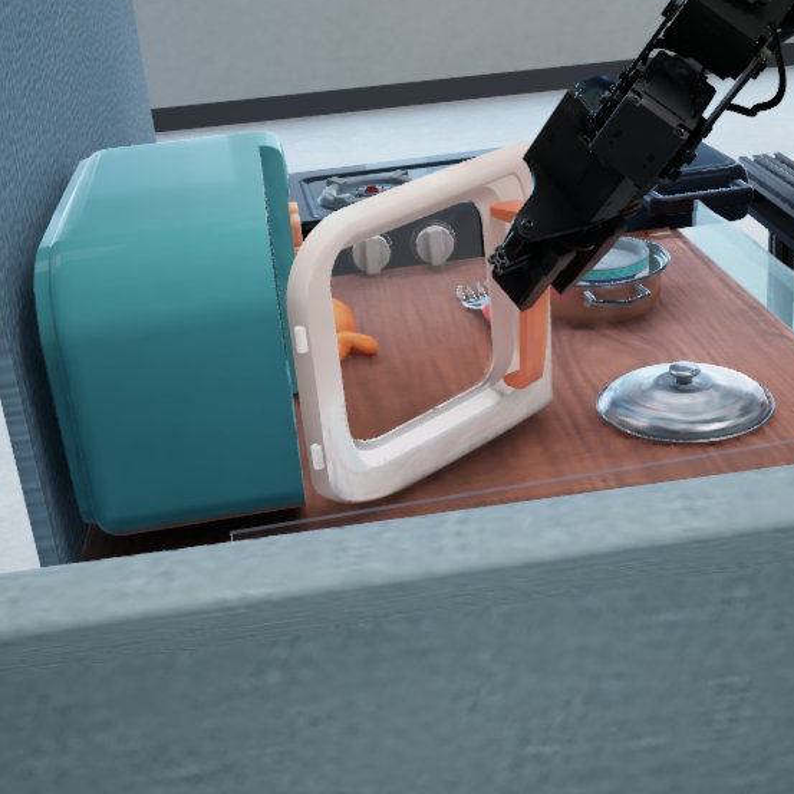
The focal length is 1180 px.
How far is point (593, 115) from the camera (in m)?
0.481
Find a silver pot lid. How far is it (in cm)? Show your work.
Location: (679, 402)
Opposite edges: (596, 402), (774, 402)
Size in pixels = 774 - 596 = 178 px
Real size ≈ 9.5 cm
Distance = focal length · real size / size in pixels = 1180 · 9.5 / 178 = 63.0 cm
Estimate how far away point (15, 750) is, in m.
0.380
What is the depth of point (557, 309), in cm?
76.7
